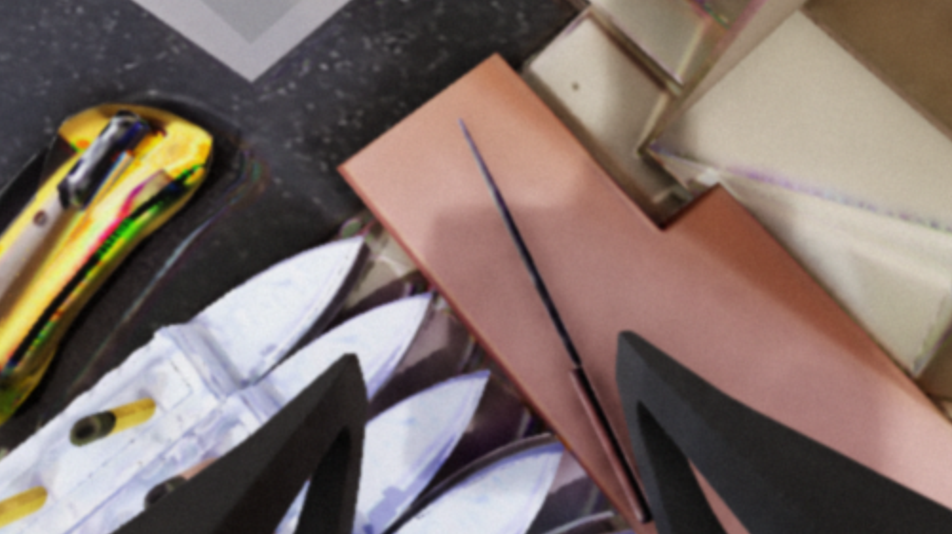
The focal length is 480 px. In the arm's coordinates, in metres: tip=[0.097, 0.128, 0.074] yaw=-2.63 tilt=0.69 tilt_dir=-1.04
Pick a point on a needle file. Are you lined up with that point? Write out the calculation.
Needle file: at (590, 394)
Spot straight below the gripper: (492, 353)
Error right in the picture ≈ 0.027 m
Error up in the picture ≈ -0.013 m
Picture right, in the arm's axes = (cos(yaw), sin(yaw)) = (cos(-2.63), sin(-2.63)) = (-0.872, -0.490)
Picture up, in the arm's axes = (-sin(yaw), cos(yaw)) = (0.490, -0.872)
Move = error right · picture right + error up · picture up = 0.027 · (-0.872, -0.490) + (-0.013) · (0.490, -0.872) = (-0.030, -0.002) m
Target = tip + move = (0.097, 0.128) + (-0.030, -0.002) = (0.067, 0.126) m
Distance to move = √((-0.030)² + (-0.002)²) = 0.030 m
Lined up (within 0.02 m)? 0.030 ≥ 0.02, so no
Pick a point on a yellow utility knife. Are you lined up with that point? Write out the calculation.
Yellow utility knife: at (50, 234)
Spot straight below the gripper: (492, 353)
Error right in the picture ≈ -0.148 m
Error up in the picture ≈ 0.051 m
Picture right, in the arm's axes = (cos(yaw), sin(yaw)) = (cos(-2.63), sin(-2.63)) = (-0.872, -0.490)
Picture up, in the arm's axes = (-sin(yaw), cos(yaw)) = (0.490, -0.872)
Move = error right · picture right + error up · picture up = -0.148 · (-0.872, -0.490) + 0.051 · (0.490, -0.872) = (0.154, 0.028) m
Target = tip + move = (0.097, 0.128) + (0.154, 0.028) = (0.251, 0.156) m
Distance to move = √(0.154² + 0.028²) = 0.157 m
Lined up (within 0.02 m)? 0.157 ≥ 0.02, so no
